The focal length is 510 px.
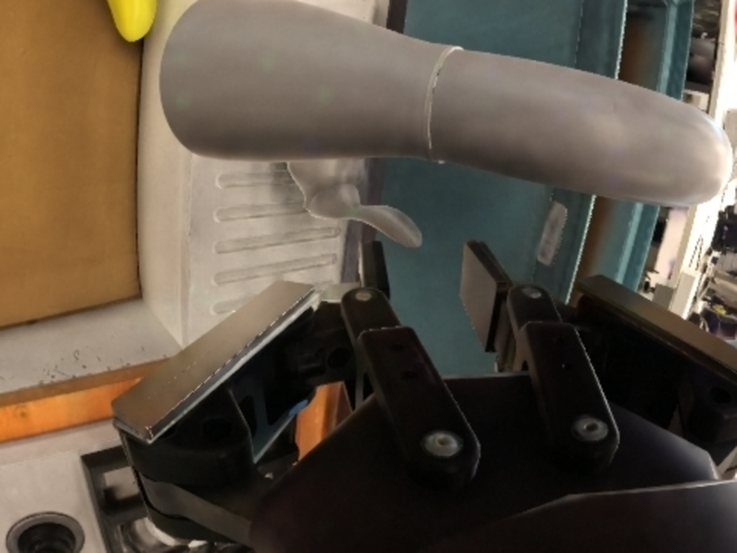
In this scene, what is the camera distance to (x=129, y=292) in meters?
0.33

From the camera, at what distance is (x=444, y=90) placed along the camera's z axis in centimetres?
7.2

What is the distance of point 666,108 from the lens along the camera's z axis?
6.8 cm

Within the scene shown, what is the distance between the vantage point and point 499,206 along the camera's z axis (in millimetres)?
204

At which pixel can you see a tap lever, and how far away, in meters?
[336, 193], 0.223 meters

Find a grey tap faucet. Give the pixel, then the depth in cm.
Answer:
(612, 141), 6.7 cm

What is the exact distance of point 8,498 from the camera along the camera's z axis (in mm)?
205

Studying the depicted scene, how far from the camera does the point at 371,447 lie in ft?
0.27

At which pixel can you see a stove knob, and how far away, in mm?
(54, 539), 220 mm

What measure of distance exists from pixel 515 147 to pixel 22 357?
28.9 cm

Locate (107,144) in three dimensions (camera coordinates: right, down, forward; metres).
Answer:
(-0.166, -0.082, 0.286)

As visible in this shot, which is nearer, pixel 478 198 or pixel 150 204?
pixel 478 198

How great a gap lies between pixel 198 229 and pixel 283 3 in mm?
183

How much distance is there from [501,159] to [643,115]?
0.02m

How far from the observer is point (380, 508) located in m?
0.07

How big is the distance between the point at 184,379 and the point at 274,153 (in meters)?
0.04

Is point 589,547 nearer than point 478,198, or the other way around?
point 589,547

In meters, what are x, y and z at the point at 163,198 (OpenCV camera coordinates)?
(-0.120, -0.045, 0.279)

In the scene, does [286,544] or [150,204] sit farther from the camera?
[150,204]

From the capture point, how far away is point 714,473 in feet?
0.24
